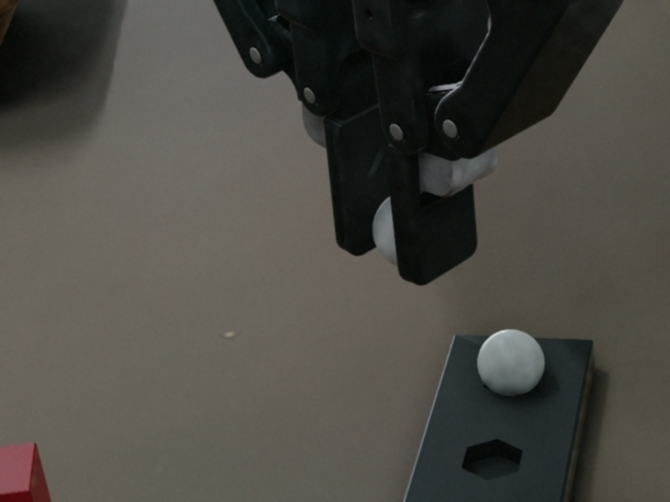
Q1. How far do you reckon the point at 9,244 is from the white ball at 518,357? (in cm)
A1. 22.7 centimetres

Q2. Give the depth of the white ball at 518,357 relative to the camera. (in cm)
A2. 49.4 centimetres

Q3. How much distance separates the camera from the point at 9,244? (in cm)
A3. 63.3 centimetres

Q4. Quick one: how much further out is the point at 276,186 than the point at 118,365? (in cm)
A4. 9.0 centimetres

